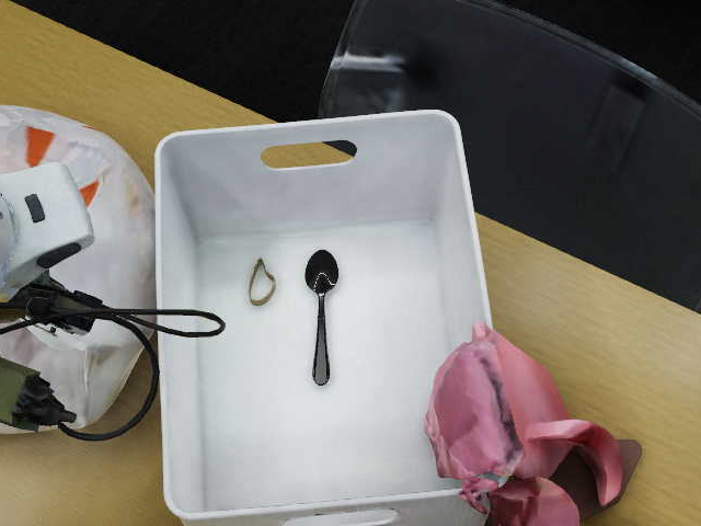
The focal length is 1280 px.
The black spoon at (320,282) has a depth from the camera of 1.29 metres.
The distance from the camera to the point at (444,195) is 1.26 metres.
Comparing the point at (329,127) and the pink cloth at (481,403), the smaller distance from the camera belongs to the pink cloth at (481,403).
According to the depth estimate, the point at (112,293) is 1.17 metres from the camera.
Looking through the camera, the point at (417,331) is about 1.27 metres away.
